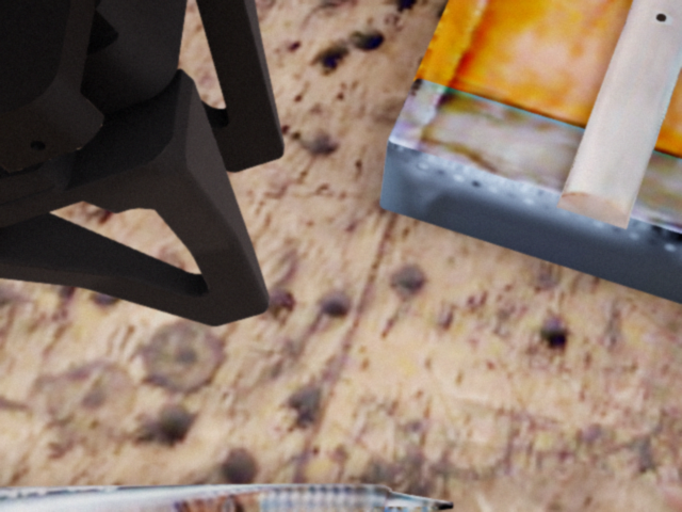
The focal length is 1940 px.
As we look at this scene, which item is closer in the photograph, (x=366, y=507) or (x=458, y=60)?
(x=366, y=507)

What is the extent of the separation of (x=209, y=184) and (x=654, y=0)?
0.725 feet

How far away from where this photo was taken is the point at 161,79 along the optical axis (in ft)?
1.105

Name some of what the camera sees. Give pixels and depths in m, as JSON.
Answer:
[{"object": "grey metal strip", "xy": [610, 141], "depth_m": 0.504}]

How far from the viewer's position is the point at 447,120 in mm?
514

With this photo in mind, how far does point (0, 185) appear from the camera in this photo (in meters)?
0.339

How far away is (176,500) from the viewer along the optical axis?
46.8cm

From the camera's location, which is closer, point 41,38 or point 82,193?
point 41,38

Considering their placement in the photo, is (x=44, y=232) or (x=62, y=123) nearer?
(x=62, y=123)

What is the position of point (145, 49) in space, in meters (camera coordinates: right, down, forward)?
(-0.034, -0.035, 0.333)

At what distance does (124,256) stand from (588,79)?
0.604 ft

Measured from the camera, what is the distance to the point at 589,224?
507mm

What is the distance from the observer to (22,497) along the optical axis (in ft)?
1.530

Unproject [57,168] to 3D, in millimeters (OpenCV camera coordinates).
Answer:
(-49, -15, 337)

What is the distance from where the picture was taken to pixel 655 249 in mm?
505

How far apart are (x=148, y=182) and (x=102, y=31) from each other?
27 millimetres

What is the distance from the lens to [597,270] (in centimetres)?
52.1
